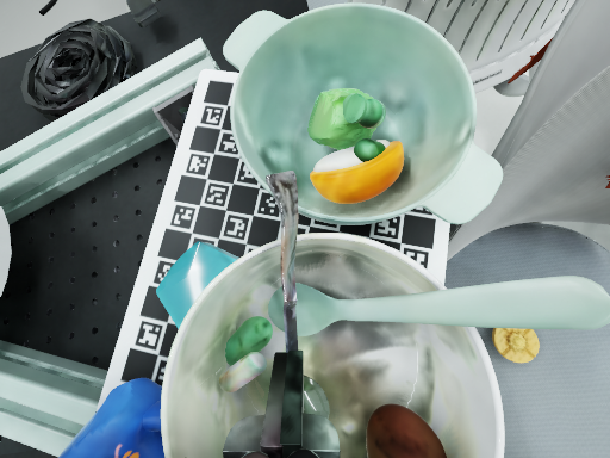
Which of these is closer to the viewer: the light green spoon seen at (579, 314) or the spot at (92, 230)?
The light green spoon seen at (579, 314).

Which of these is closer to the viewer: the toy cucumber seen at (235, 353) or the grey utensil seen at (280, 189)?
The grey utensil.

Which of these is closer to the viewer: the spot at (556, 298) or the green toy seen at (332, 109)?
The spot at (556, 298).

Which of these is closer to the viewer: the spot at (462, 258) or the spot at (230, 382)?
The spot at (230, 382).

